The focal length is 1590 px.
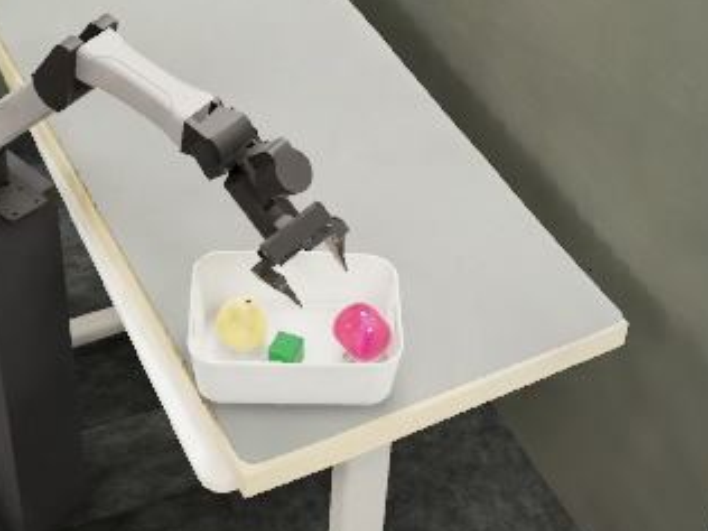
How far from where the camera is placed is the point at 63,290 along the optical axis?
2.596 meters

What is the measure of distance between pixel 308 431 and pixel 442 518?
943 millimetres

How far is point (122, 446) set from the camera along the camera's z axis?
3.085 meters

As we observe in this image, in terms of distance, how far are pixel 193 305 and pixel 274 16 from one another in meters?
0.802

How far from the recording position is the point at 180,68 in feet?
8.739

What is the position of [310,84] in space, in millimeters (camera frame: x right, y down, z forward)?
(-73, -302, 2651)

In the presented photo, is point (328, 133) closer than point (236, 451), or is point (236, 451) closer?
point (236, 451)

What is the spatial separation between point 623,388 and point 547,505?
0.439 meters

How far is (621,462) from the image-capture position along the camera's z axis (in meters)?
2.756

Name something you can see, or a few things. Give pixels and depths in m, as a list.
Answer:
- red apple [373, 334]: 2.145 m
- yellow pear [245, 330]: 2.166 m

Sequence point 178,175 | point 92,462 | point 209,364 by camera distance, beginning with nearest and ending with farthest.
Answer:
point 209,364 < point 178,175 < point 92,462

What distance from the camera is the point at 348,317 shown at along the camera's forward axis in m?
2.154

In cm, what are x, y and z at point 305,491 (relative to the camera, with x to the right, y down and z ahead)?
(-9.0, 42.6, 302.6)

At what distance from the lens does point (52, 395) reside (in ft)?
8.937

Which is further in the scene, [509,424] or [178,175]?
[509,424]

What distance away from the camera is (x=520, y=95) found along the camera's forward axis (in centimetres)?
271.9

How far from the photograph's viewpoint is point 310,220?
1.976 metres

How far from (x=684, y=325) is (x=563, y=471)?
0.628 metres
